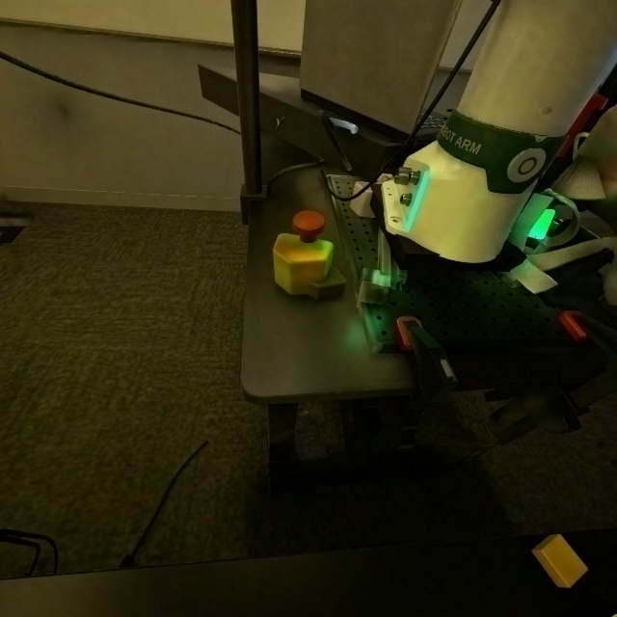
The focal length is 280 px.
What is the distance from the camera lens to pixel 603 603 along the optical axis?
267mm

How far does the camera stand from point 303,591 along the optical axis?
0.835ft

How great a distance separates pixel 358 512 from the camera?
90.2 cm

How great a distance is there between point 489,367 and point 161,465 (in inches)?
41.14

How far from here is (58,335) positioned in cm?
124.6

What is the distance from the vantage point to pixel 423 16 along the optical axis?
0.443 m

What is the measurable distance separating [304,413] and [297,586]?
2.836 ft

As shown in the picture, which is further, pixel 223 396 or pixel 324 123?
pixel 223 396

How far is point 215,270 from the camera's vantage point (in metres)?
1.629

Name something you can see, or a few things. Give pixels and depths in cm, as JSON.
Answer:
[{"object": "emergency stop box", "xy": [296, 254], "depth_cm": 34.2}, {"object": "yellow block", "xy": [554, 559], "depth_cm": 27.3}]

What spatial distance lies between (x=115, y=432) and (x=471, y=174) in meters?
1.258

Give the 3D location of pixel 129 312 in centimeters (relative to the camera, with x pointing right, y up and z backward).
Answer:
(-87.4, -2.1, -136.5)

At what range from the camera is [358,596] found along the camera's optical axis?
10.07 inches

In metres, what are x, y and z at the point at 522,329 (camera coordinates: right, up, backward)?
(0.271, -0.026, -0.355)

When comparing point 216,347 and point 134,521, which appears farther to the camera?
point 216,347

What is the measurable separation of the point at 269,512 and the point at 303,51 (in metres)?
1.270

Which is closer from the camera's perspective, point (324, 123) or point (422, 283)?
point (422, 283)

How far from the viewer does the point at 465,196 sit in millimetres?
316
